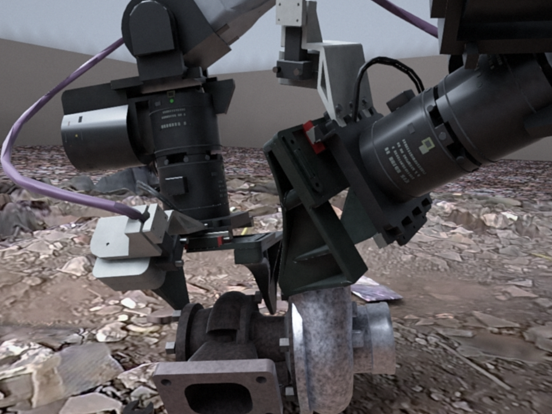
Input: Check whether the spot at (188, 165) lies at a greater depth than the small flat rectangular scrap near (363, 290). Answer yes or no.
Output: No
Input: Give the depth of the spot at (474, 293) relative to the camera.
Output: 656 mm
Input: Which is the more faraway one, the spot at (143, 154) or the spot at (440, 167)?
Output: The spot at (143, 154)
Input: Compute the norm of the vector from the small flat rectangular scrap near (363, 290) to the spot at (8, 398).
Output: 444 mm
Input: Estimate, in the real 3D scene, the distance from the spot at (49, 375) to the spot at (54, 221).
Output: 724 mm
